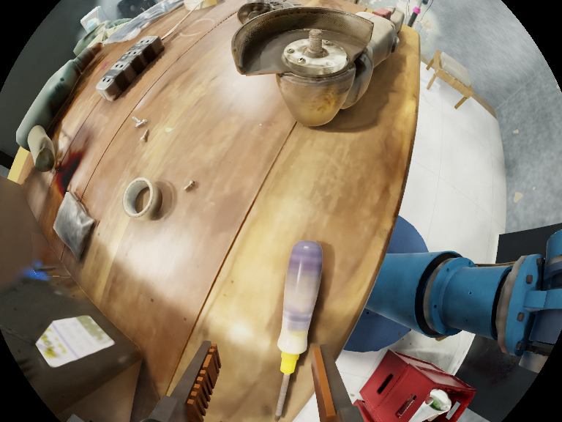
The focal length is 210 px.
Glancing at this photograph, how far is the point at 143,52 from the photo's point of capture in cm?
20.3

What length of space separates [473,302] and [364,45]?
32.0cm

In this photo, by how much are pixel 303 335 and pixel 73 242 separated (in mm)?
267

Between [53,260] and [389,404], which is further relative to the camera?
[389,404]

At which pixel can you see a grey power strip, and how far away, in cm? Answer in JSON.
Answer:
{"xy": [146, 47], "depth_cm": 20.2}

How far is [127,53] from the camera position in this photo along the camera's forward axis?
203 mm

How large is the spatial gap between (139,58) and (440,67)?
5.787 feet

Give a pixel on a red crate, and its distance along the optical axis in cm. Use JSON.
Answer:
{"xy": [398, 365], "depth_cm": 66.5}

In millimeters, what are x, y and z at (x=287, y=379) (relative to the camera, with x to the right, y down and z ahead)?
(6, 139, 135)

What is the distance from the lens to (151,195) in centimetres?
16.3

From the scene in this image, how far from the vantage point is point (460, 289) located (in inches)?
8.01

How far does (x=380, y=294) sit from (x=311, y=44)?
0.449 meters

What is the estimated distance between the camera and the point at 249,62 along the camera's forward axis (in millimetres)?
139

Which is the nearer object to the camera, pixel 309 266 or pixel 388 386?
pixel 309 266

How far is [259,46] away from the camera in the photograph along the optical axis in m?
0.146

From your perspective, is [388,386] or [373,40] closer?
[373,40]

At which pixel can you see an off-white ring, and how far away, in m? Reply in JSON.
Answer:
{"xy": [129, 204], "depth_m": 0.171}

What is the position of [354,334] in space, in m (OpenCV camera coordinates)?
(0.248, 0.416, 0.595)

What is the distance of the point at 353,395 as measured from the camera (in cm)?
75.1

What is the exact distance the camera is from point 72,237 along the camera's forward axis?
0.158 meters

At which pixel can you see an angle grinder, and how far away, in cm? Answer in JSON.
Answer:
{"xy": [328, 68], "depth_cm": 12.5}
